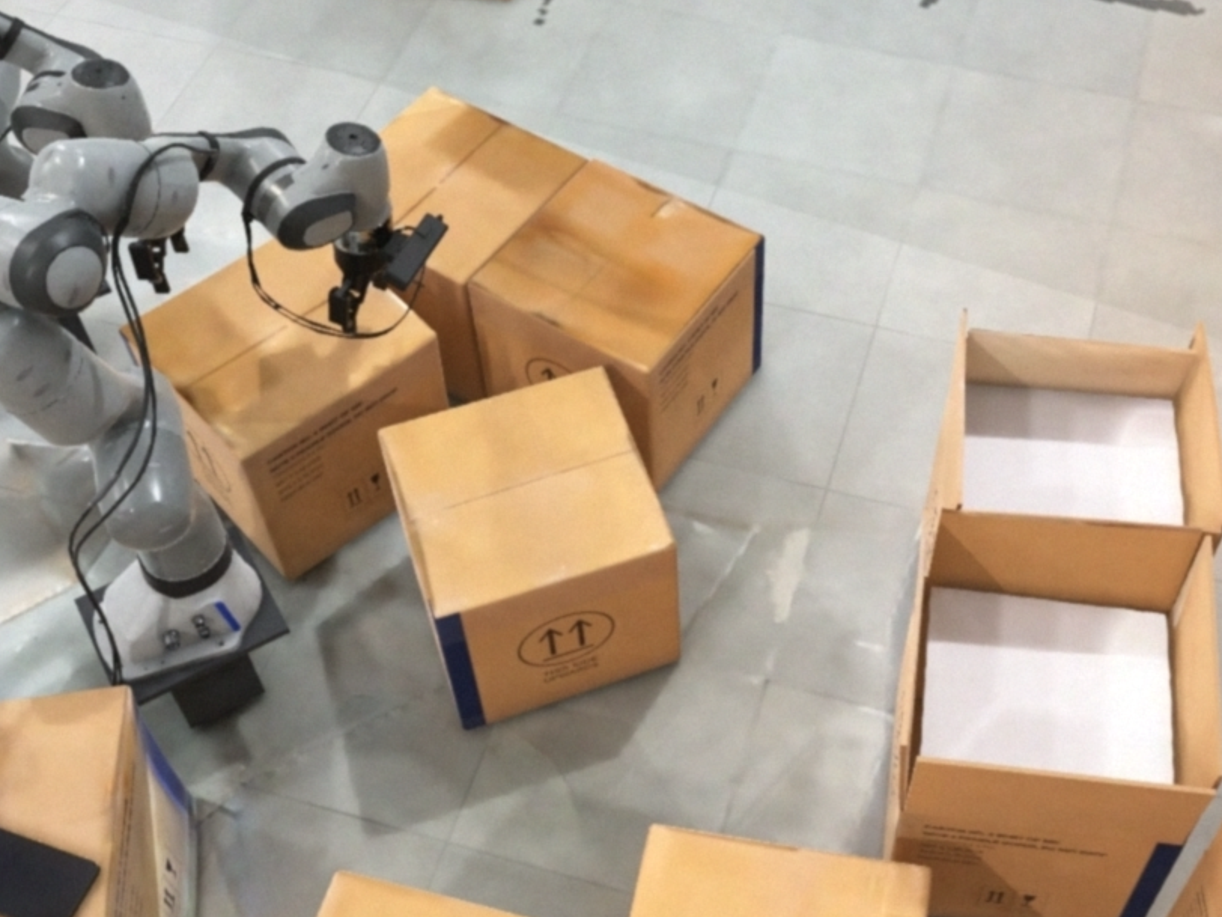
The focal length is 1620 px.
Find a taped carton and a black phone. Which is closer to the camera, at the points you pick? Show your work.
Taped carton: pixel (494, 559), depth ≈ 215.1 cm
Black phone: pixel (38, 875), depth ≈ 185.8 cm
Depths: 185.8 < 215.1
Closer: black phone
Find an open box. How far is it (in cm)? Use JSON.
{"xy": [1037, 372], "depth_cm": 226.2}
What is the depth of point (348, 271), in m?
2.207
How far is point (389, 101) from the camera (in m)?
3.185
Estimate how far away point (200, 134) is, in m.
2.004
